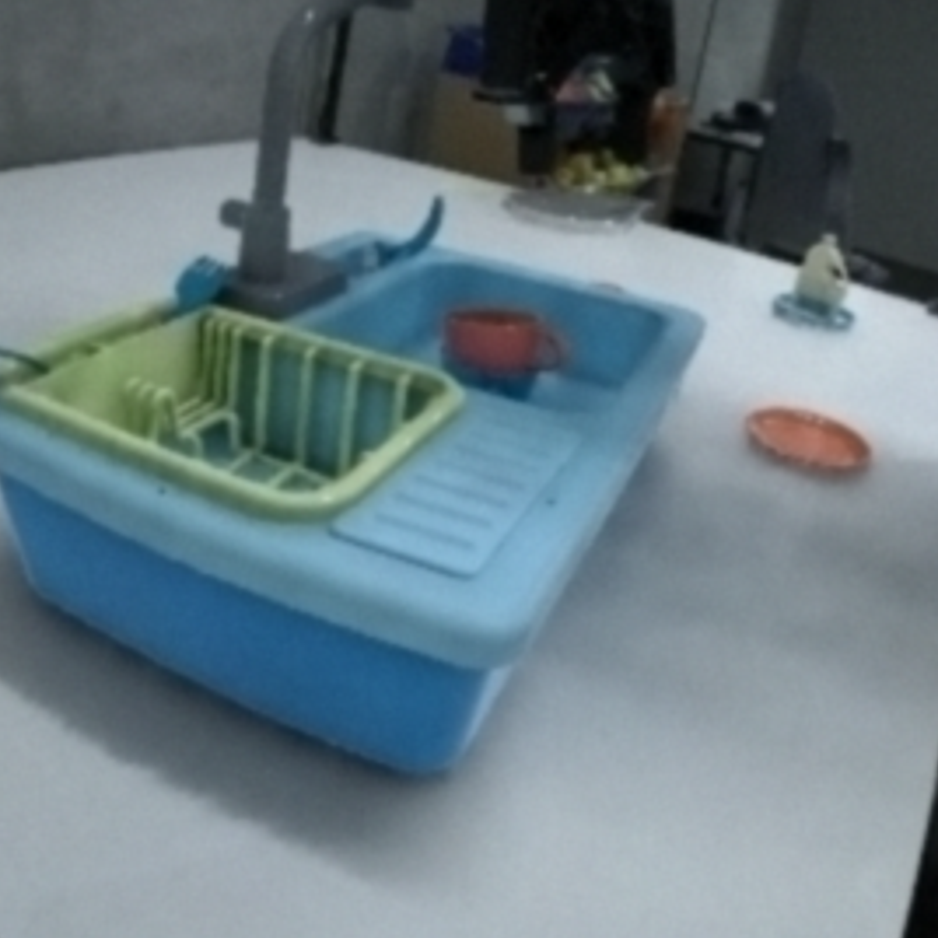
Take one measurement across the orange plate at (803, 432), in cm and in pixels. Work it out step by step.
Real span ≈ 9.8 cm
Edge pixels: (745, 417), (867, 458)
Span in pixels = √((867 - 745)² + (458 - 417)²) = 129 px
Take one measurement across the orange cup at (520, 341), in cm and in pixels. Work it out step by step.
Real span ≈ 6.6 cm
Edge pixels: (445, 341), (566, 341)
Span in pixels = 566 - 445 = 121 px
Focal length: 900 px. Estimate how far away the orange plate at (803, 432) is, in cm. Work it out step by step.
Depth = focal length × real span / span in pixels = 900 × 9.8 / 129 = 68.4 cm
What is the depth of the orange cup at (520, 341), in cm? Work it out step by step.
Depth = focal length × real span / span in pixels = 900 × 6.6 / 121 = 49.1 cm
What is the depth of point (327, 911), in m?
0.24
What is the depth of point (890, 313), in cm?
111.1
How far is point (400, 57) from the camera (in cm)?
192.2
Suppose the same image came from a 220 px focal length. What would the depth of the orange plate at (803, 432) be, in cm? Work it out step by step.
Depth = focal length × real span / span in pixels = 220 × 9.8 / 129 = 16.7 cm
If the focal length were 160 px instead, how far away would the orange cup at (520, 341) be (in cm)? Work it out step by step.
Depth = focal length × real span / span in pixels = 160 × 6.6 / 121 = 8.7 cm
